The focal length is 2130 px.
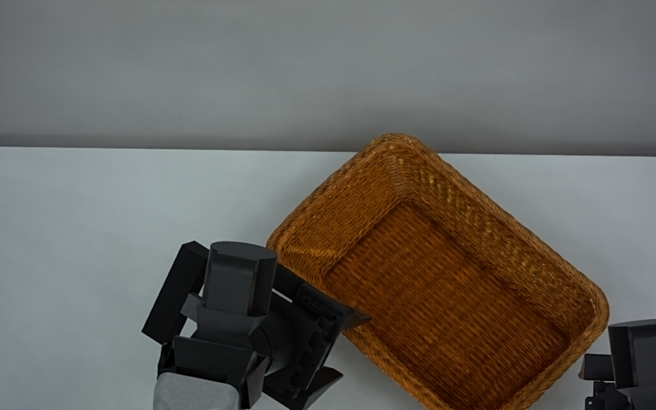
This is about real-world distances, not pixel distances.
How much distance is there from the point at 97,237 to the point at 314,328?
1.156 ft

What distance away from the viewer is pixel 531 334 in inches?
80.12

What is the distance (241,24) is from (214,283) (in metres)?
0.35

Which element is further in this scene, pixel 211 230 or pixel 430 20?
pixel 211 230

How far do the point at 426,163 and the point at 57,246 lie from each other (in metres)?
0.38

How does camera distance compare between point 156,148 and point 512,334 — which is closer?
point 512,334

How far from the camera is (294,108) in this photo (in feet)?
7.01

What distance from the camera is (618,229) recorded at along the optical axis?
2.10 metres

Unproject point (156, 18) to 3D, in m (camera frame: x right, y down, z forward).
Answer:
(-0.161, -0.175, 1.998)

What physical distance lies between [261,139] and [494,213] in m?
0.30

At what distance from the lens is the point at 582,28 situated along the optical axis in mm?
1988

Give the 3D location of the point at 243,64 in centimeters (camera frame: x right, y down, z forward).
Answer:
(-8.2, -13.6, 206.6)

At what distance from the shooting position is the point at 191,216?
6.960ft

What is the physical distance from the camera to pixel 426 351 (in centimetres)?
203.1

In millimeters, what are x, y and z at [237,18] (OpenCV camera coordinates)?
(-85, -175, 1993)

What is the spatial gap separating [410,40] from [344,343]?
0.978 ft

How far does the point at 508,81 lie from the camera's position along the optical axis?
207.6 centimetres

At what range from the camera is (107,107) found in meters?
2.15

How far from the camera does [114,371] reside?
2.04 metres

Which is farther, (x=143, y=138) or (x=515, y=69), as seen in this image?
(x=143, y=138)

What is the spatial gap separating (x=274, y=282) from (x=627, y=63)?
422 millimetres
